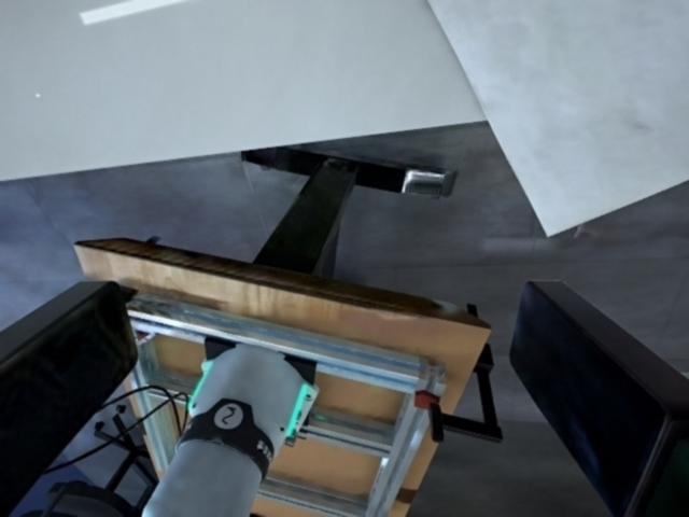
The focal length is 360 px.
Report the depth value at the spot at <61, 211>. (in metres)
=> Estimated at 1.465 meters.
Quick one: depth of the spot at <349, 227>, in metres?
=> Somewhere near 1.275 meters.
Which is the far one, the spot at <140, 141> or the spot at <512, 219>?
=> The more distant is the spot at <512, 219>.
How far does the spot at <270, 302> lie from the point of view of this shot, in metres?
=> The spot at <270, 302> sits about 0.532 meters away.
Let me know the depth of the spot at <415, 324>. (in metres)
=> Its depth is about 0.505 meters.
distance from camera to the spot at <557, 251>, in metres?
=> 1.189 meters, roughly.
